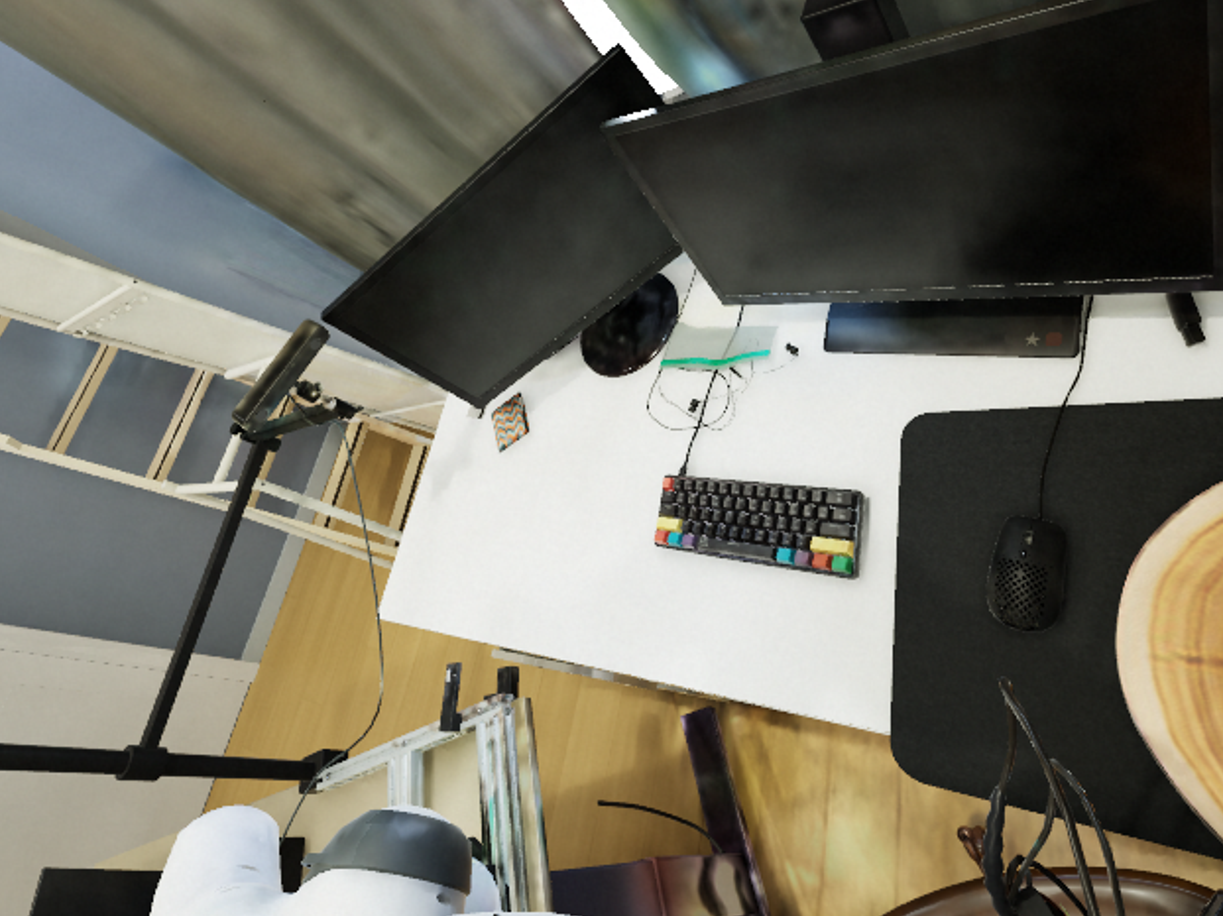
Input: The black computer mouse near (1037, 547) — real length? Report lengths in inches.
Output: 4.5
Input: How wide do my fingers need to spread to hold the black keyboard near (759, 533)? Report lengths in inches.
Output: 4.2
